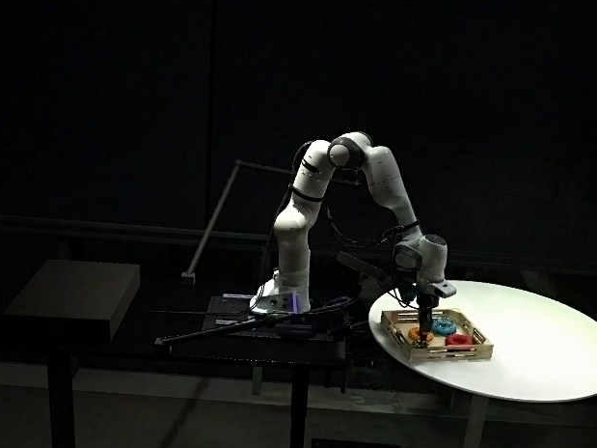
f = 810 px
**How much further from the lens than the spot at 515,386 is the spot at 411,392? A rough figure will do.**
1.9m.

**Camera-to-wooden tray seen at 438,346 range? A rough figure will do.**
2.8m.

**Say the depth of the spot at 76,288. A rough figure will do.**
2.9m.

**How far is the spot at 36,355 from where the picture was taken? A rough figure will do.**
2.7m.

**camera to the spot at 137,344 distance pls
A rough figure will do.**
2.7m.

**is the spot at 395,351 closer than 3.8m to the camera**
Yes.

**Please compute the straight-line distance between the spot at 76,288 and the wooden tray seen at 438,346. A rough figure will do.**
1.3m.

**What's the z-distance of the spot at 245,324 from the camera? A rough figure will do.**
2.4m.

